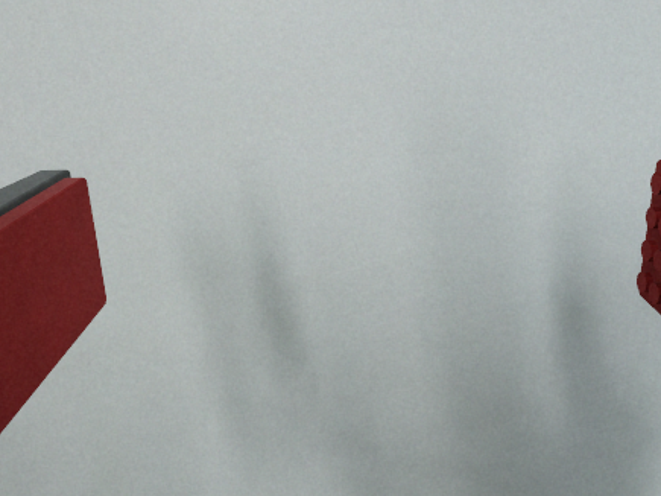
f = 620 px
What distance is the spot at (x=386, y=391) from the camera at? Tell me briefly.

From the viewpoint of this photo, the spot at (x=386, y=391) is 8.7 inches away.

What distance is the spot at (x=207, y=341) from the camera at? Tell me briefly.

From the viewpoint of this photo, the spot at (x=207, y=341) is 8.4 inches away.

What distance is the spot at (x=234, y=60) from the camera at? Tell me briefly.

From the viewpoint of this photo, the spot at (x=234, y=60) is 7.1 inches away.

What distance is the spot at (x=307, y=183) from the camera at? Tell me briefly.

From the viewpoint of this photo, the spot at (x=307, y=183) is 7.6 inches away.

What distance is the spot at (x=642, y=438) from the camera at? Tell me briefly.

From the viewpoint of this photo, the spot at (x=642, y=438) is 8.9 inches away.

What distance is the spot at (x=625, y=172) from the camera at? Tell me briefly.

From the viewpoint of this photo, the spot at (x=625, y=172) is 7.5 inches away.

